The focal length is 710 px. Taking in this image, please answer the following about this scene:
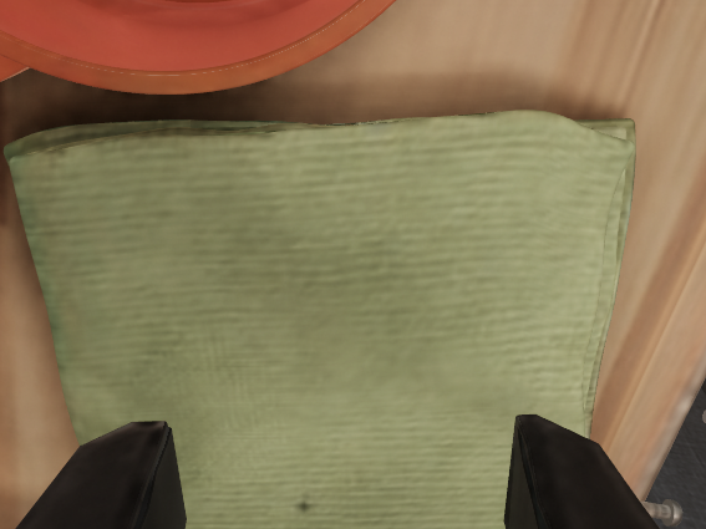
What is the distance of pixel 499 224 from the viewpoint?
11.6cm

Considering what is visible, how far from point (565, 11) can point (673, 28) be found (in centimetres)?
1.7

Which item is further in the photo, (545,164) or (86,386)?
(86,386)

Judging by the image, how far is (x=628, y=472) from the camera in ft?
0.511

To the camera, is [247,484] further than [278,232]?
Yes

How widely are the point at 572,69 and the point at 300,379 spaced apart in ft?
0.230

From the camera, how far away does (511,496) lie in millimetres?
113

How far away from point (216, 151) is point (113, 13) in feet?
0.086

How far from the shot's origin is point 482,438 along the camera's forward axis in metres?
0.133

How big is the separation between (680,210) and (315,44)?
76 mm

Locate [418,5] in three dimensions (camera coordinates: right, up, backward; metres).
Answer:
(0.010, 0.041, -0.112)

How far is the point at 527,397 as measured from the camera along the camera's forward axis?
12.9cm

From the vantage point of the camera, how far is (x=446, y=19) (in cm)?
11.3

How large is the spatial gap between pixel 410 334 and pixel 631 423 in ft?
0.195

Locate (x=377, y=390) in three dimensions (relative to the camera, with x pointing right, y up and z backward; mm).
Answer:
(5, -23, -129)

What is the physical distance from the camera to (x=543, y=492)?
9.4 centimetres

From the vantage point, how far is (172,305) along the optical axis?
4.82 inches

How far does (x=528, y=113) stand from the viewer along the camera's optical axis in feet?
0.354

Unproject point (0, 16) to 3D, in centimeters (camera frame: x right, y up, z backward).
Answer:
(-4.5, 3.2, -9.3)
